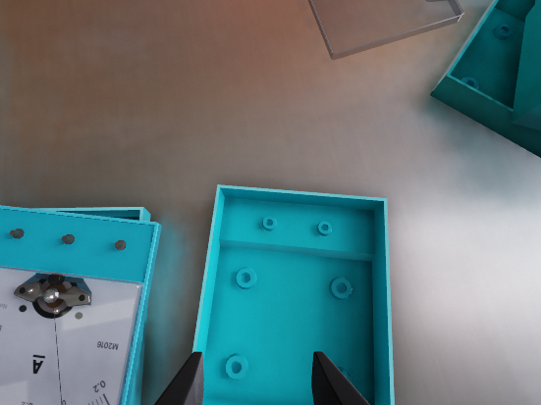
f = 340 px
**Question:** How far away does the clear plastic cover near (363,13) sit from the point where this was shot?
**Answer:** approx. 241 mm

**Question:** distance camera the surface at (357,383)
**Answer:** approx. 187 mm

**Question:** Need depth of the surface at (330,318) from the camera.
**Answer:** approx. 196 mm

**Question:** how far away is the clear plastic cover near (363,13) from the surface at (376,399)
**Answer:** approx. 242 mm

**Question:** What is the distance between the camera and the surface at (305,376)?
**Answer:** approx. 188 mm

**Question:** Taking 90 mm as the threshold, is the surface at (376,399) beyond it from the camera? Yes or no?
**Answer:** yes

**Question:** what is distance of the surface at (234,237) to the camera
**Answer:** approx. 202 mm

